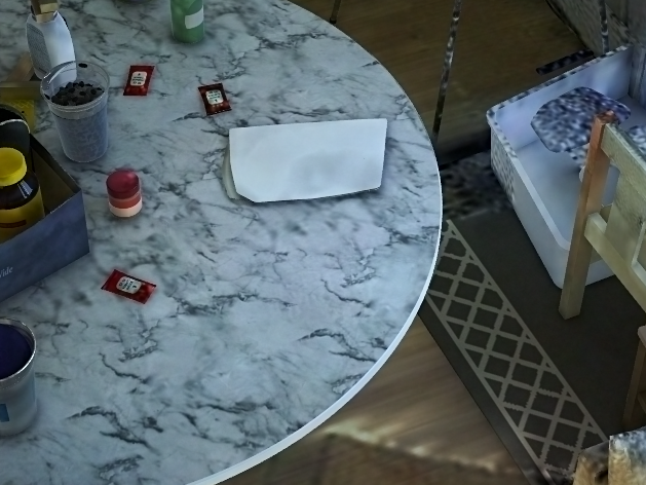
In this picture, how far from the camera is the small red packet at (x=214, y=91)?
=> 219 cm
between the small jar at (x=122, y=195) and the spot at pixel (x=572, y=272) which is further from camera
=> the spot at pixel (x=572, y=272)
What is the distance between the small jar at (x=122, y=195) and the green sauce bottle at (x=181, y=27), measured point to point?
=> 38 cm
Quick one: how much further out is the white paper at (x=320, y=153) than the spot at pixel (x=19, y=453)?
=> 34 cm
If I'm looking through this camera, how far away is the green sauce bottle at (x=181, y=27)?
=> 225 cm
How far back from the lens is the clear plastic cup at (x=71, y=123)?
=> 202 cm
